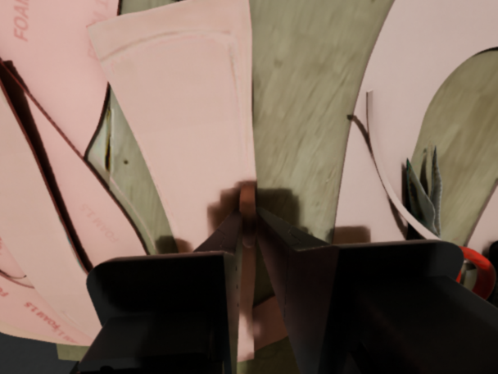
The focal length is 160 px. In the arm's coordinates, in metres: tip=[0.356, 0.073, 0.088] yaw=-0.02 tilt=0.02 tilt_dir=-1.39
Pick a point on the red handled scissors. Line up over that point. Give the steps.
Red handled scissors: at (431, 209)
Spot straight below the gripper: (242, 198)
Offset right in the image: about 0.156 m
Offset up in the image: about -0.014 m
Image right, in the arm's axes = (cos(yaw), sin(yaw)) = (cos(-0.02), sin(-0.02)) = (1.000, -0.020)
Image up, in the arm's axes = (-sin(yaw), cos(yaw)) = (0.020, 1.000)
Move = offset right * image right + offset up * image up = 0.156 * (1.000, -0.020) + (-0.014) * (0.020, 1.000) = (0.156, -0.017) m
New position = tip + move = (0.356, 0.073) + (0.156, -0.017) = (0.512, 0.056) m
Length of the move = sqrt(0.156^2 + (-0.017)^2) = 0.157 m
Lined up before the move (within 0.02 m)? 0.157 >= 0.02, so no
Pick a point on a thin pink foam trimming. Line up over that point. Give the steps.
Thin pink foam trimming: at (418, 229)
Spot straight below the gripper: (242, 198)
Offset right in the image: about 0.141 m
Offset up in the image: about -0.026 m
Image right, in the arm's axes = (cos(yaw), sin(yaw)) = (cos(-0.02), sin(-0.02)) = (1.000, -0.020)
Image up, in the arm's axes = (-sin(yaw), cos(yaw)) = (0.020, 1.000)
Move = offset right * image right + offset up * image up = 0.141 * (1.000, -0.020) + (-0.026) * (0.020, 1.000) = (0.140, -0.029) m
New position = tip + move = (0.356, 0.073) + (0.140, -0.029) = (0.496, 0.044) m
Length of the move = sqrt(0.140^2 + (-0.029)^2) = 0.143 m
Lined up before the move (within 0.02 m)? 0.143 >= 0.02, so no
